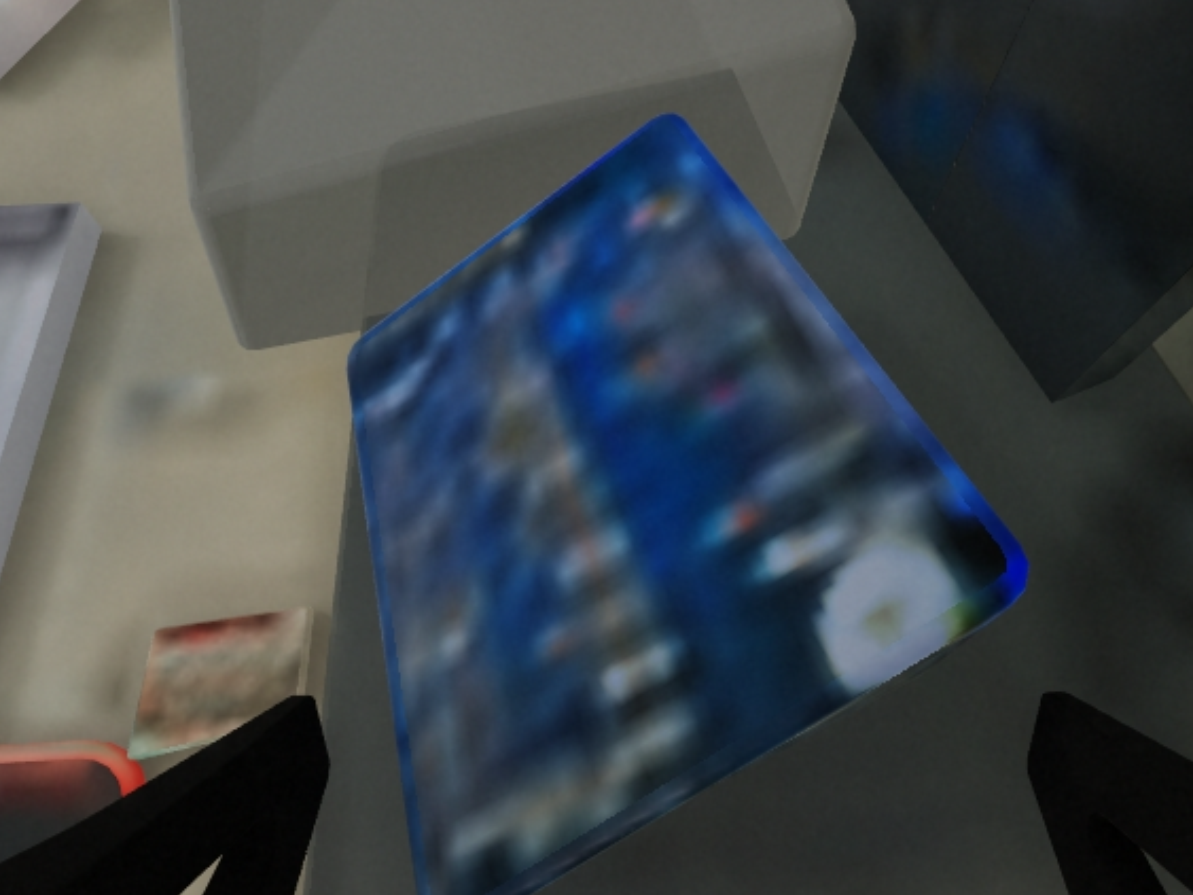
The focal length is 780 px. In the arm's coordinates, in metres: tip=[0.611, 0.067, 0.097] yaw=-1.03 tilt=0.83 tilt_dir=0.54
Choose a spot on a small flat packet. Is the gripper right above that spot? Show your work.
Small flat packet: at (221, 667)
Spot straight below the gripper: (672, 738)
Offset right in the image ≈ -0.084 m
Offset up in the image ≈ 0.013 m
Image right, in the arm's axes = (cos(yaw), sin(yaw)) = (cos(-1.03), sin(-1.03)) = (0.515, -0.857)
Image up, in the arm's axes = (-sin(yaw), cos(yaw)) = (0.857, 0.515)
Move = offset right × image right + offset up × image up = -0.084 × (0.515, -0.857) + 0.013 × (0.857, 0.515) = (-0.032, 0.079) m
New position = tip + move = (0.611, 0.067) + (-0.032, 0.079) = (0.579, 0.146) m
Distance to move = √((-0.032)² + 0.079²) = 0.085 m
Lined up (within 0.02 m)? 0.085 ≥ 0.02, so no
